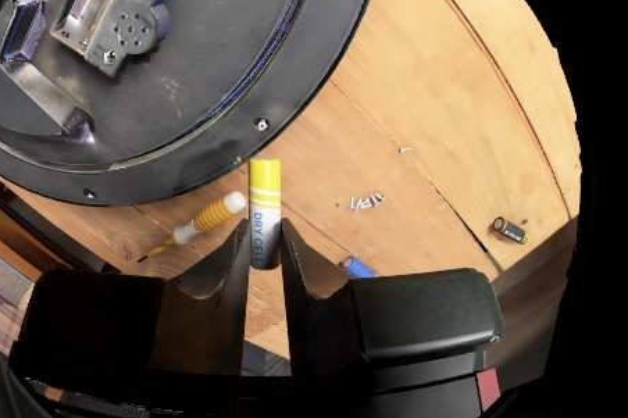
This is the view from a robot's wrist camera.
Please report the left/right offset of the grey perforated block from the gripper. Reply in plain English.
Should be 6.6 cm to the left.

How far left/right must the TCP travel to sit in line with the yellow screwdriver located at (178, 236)? Reply in plain English.
It's 7.4 cm to the left.

What advance is still needed to bring the fingertips level with the grey perforated block? Reply in plain English.
About 7.4 cm.

